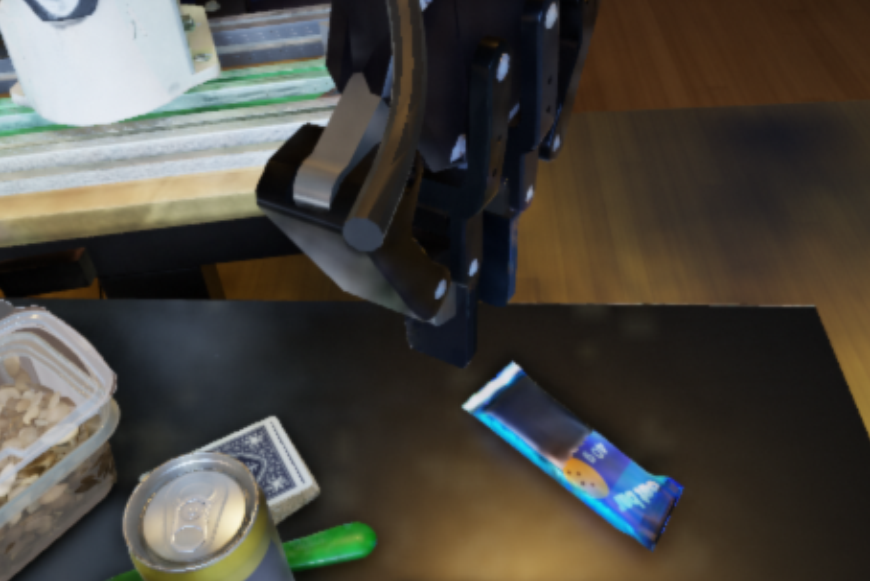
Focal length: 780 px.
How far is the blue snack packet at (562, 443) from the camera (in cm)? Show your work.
Real span ≈ 13.9 cm
Endpoints: (484, 385), (666, 519)
Apparent span = √((666 − 484)² + (519 − 385)²) = 226 px
Depth = focal length × real span / apparent span = 780 × 13.9 / 226 = 48.0 cm
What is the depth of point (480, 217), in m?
0.20
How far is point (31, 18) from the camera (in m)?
0.61
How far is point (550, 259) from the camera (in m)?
1.74
